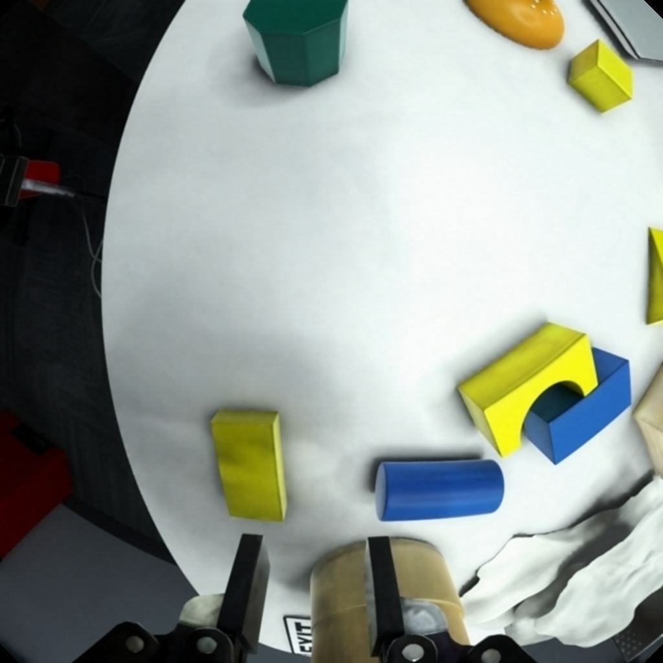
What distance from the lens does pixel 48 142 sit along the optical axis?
66.6cm

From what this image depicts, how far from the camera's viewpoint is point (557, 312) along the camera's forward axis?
13.4cm

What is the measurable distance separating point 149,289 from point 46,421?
4.854 feet

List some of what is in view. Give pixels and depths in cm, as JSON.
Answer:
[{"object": "blue cylinder block", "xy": [458, 487], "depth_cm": 12.4}, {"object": "yellow arch block", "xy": [497, 399], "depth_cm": 11.2}]

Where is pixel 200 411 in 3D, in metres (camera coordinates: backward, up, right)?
(-0.145, -0.040, -0.066)

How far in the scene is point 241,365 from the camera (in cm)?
14.0

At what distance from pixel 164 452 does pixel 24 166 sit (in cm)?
15.9

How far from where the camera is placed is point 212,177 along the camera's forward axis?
12.3 cm

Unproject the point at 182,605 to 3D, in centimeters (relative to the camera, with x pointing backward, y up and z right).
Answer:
(-79.4, -107.1, -58.3)

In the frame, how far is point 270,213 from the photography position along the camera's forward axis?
126mm

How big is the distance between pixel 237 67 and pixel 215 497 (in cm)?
23.1

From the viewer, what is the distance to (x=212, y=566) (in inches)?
6.79

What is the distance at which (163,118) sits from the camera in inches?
4.54

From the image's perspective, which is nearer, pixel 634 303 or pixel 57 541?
pixel 634 303

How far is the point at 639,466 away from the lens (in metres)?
0.16

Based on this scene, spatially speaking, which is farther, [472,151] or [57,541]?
[57,541]

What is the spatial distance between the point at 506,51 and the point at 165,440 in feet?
0.95
